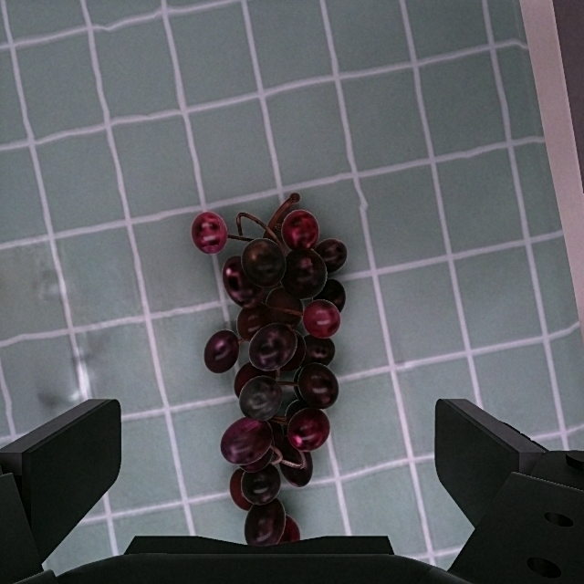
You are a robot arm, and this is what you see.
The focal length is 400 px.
**Question:** What's the remaining forward stroke to the point at (237, 190)?
**Answer:** 85 millimeters.

**Question:** How far are the tips of the gripper jaws from the point at (54, 386)?
**Answer:** 143 millimeters.

**Question:** Are my fingertips within 50 millimeters of the point at (421, 263)?
**Answer:** No.

**Question:** Is the point at (237, 190) within 39 millimeters of the gripper's line of approach?
**Answer:** No.

